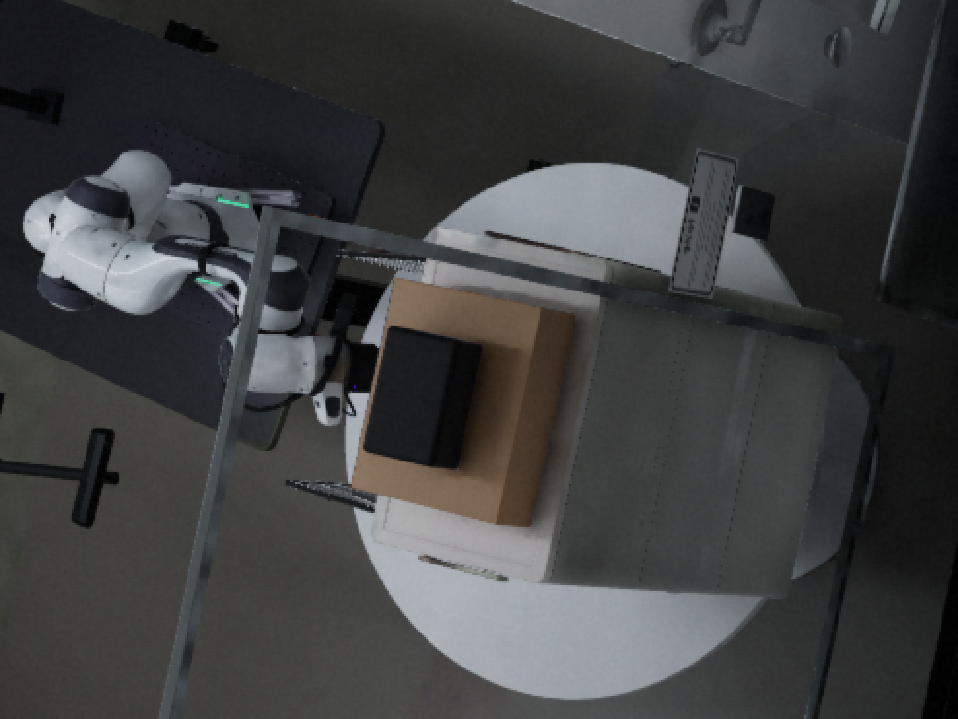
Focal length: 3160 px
Operator: Let me know whether the black case at column 405, row 403 exceeds 0.31 metres in width. (Y/N)
Robot: N
Operator: Guess how far the black case at column 405, row 403 is from the lens. Report lengths in m. No need to be exact. Use a full sentence.
Robot: In camera coordinates, the black case at column 405, row 403 has a depth of 4.4 metres.
